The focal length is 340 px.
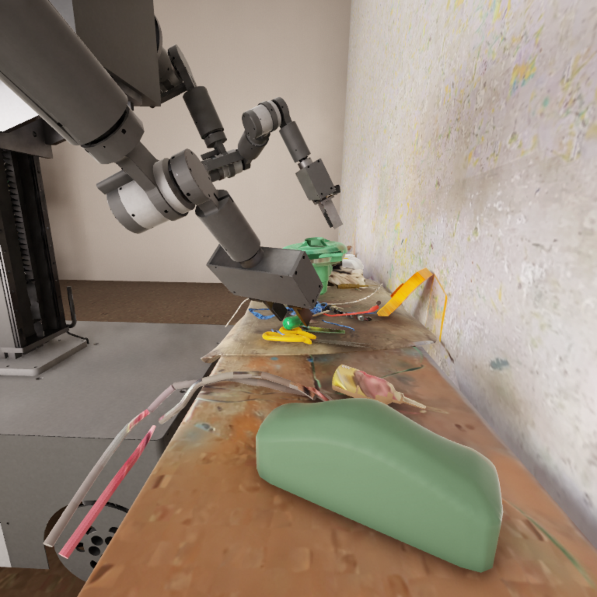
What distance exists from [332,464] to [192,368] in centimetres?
57.1

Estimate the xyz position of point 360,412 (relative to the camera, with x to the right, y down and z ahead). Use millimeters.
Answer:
(45, 84, 250)

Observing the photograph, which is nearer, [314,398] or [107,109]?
[107,109]

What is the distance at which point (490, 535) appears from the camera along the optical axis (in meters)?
0.200

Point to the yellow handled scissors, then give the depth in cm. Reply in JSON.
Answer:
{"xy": [304, 335], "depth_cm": 58.5}

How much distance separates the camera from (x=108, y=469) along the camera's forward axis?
530 mm

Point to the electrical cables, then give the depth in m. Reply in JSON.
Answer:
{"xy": [126, 429], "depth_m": 0.374}

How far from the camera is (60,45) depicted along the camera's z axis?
0.244m

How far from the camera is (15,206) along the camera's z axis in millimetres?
701

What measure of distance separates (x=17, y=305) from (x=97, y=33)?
20.90 inches

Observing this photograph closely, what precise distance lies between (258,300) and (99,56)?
1.549 ft

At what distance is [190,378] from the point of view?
70.3 cm

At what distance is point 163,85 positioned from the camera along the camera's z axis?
3.146 ft

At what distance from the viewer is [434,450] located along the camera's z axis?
227mm

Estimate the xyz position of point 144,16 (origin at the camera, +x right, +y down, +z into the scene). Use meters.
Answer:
(-0.313, -0.575, 0.694)

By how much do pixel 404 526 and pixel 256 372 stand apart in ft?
0.749

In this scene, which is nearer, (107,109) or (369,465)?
(369,465)

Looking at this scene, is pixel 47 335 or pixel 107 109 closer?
pixel 107 109

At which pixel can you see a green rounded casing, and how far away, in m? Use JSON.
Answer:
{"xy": [378, 453], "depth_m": 0.222}

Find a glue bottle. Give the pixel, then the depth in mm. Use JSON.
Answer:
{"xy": [354, 387], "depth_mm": 390}

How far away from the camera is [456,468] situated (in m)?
0.218
